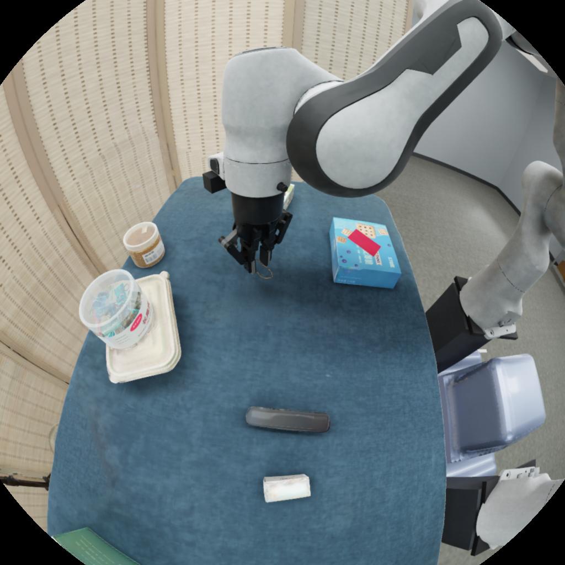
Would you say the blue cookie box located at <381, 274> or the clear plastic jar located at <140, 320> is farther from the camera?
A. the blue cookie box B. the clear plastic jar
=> A.
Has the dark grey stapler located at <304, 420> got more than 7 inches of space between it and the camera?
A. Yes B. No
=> A.
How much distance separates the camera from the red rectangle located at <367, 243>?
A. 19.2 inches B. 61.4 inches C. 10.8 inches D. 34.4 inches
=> A.
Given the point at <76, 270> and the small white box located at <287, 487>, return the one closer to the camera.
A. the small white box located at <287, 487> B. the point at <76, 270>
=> A.
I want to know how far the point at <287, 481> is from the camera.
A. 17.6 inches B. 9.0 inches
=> B.
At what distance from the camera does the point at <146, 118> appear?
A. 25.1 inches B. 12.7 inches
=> A.
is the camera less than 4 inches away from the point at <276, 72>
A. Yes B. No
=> B.
